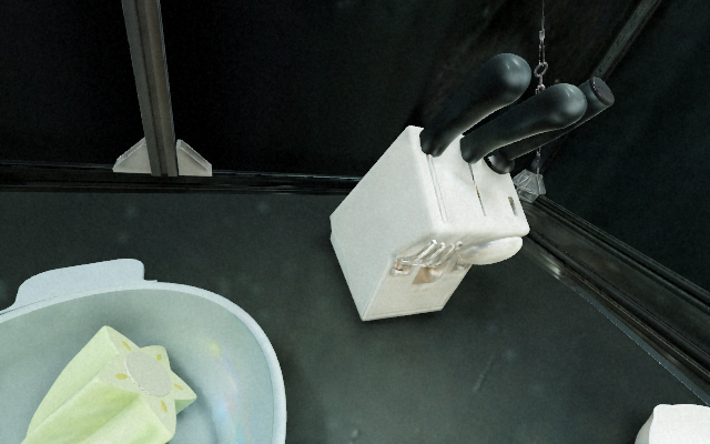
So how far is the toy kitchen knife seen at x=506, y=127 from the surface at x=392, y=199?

About 0.067 meters

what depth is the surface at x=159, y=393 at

About 0.103 meters

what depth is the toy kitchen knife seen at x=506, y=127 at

About 0.128 meters

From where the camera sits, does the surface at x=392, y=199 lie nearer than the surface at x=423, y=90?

Yes

